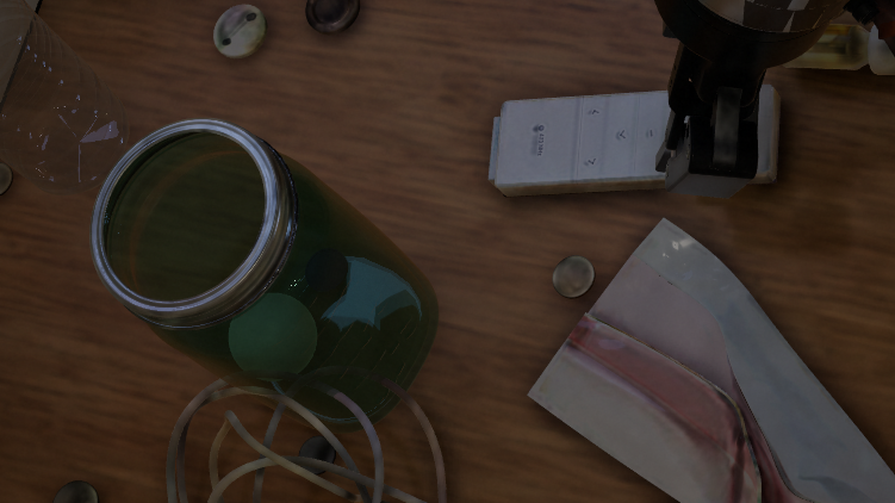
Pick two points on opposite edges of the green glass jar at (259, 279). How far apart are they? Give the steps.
Real size: about 9.2 cm
Opposite edges: (202, 367), (323, 182)
Size in pixels = sqrt((323 - 202)^2 + (367 - 182)^2) = 221 px
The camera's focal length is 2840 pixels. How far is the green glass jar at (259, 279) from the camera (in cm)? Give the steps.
Depth = focal length * real size / size in pixels = 2840 * 9.2 / 221 = 118.2 cm
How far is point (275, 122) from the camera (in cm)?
135.8
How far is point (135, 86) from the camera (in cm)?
139.2
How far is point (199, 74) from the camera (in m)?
1.383
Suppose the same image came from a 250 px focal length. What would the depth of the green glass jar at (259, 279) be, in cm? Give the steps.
Depth = focal length * real size / size in pixels = 250 * 9.2 / 221 = 10.4 cm
